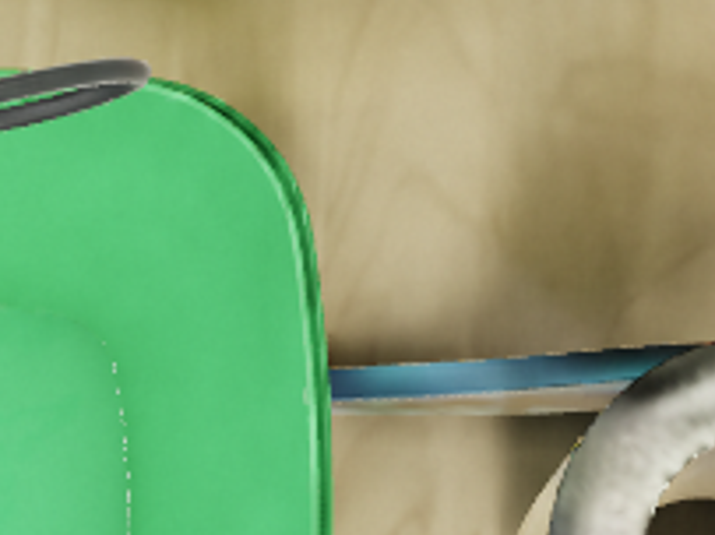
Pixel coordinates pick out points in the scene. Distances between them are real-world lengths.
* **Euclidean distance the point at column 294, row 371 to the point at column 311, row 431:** 0.8 inches
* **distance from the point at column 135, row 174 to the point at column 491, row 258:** 4.8 inches
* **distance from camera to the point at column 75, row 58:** 48.6 inches
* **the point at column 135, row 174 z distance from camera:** 45.4 inches
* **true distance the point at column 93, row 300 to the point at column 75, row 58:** 3.2 inches
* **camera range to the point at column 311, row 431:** 43.7 inches
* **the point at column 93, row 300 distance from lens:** 46.7 inches
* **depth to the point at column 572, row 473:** 42.0 inches
